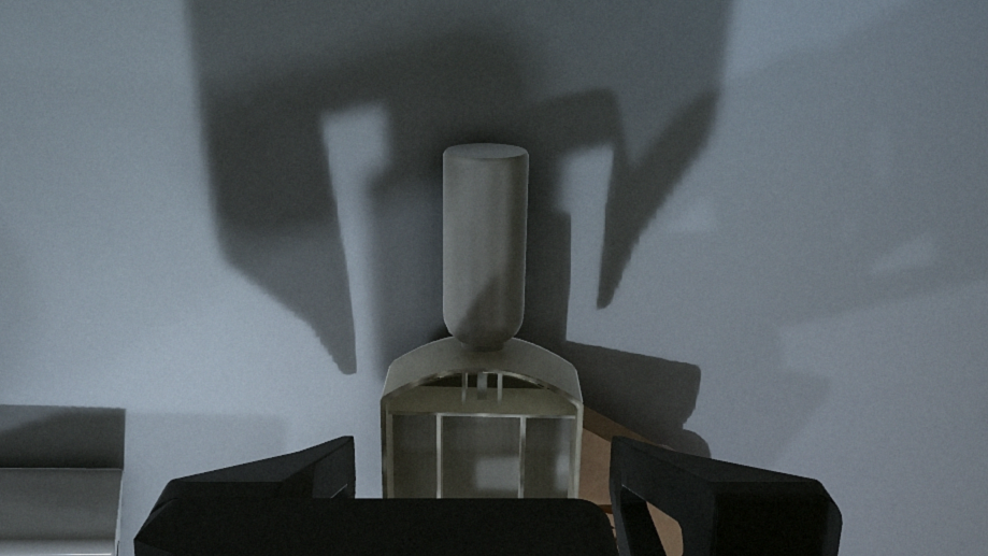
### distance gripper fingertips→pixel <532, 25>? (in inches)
around 4.0 inches

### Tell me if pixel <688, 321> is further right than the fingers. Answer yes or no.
yes

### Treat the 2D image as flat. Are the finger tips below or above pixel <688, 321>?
below

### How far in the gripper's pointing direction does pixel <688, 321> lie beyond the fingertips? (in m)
around 0.040 meters

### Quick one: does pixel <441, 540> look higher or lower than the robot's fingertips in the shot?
lower

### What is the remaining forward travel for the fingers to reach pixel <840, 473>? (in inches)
around 2.7 inches

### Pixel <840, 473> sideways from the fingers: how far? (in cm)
right 11.8 centimeters

